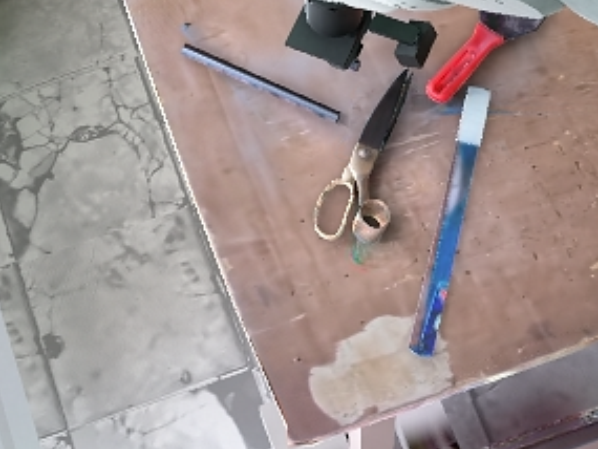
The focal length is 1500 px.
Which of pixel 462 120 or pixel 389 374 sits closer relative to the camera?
pixel 389 374

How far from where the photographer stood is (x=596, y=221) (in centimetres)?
160.0

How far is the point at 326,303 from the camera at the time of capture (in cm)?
157.6

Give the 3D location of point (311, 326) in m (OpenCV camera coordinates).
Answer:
(0.013, 0.106, 1.567)

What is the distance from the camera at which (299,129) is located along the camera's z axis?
165.4 cm

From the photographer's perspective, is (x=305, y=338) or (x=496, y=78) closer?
(x=305, y=338)

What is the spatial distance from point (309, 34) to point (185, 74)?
8.68 inches

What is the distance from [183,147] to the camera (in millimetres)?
1649

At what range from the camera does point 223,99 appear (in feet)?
5.479

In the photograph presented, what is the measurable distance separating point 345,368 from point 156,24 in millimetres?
460

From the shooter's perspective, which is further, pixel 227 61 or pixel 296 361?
pixel 227 61

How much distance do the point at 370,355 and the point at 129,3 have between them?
502 millimetres

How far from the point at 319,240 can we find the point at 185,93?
233 millimetres

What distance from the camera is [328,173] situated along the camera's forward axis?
163.2cm

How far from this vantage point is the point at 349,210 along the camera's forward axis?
160.6 cm

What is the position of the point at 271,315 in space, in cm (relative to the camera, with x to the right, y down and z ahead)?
(-2.9, 9.6, 157.3)

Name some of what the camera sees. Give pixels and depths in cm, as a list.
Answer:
- scissors (372,129): 163.5 cm
- long flat blue strip (426,303): 156.9 cm
- red handled scraper (447,82): 165.3 cm

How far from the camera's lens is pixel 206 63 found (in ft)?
5.513
